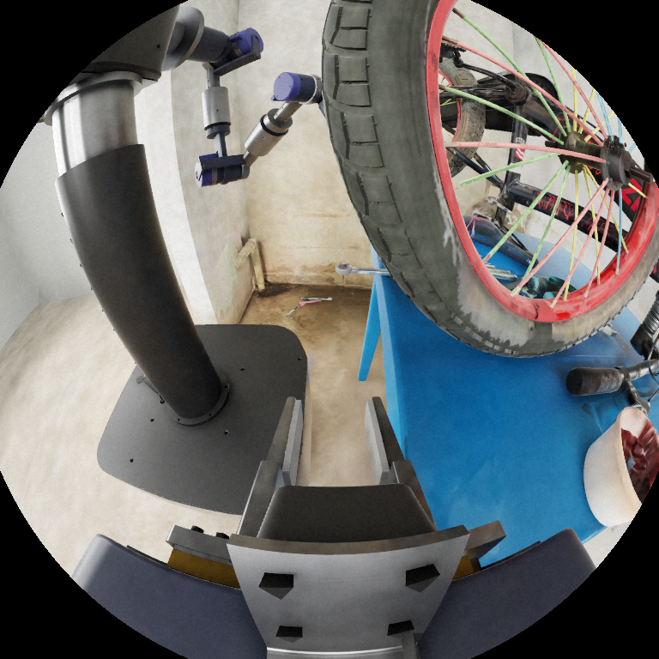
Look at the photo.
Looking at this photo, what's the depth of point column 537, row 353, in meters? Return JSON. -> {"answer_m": 0.19}
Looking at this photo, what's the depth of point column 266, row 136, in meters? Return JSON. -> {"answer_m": 0.41}
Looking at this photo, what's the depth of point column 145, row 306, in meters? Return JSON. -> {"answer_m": 0.32}
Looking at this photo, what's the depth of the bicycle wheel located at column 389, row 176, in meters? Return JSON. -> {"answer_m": 0.10}
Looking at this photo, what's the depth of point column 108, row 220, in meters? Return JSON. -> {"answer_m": 0.21}
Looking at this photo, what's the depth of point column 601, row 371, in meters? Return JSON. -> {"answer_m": 0.15}
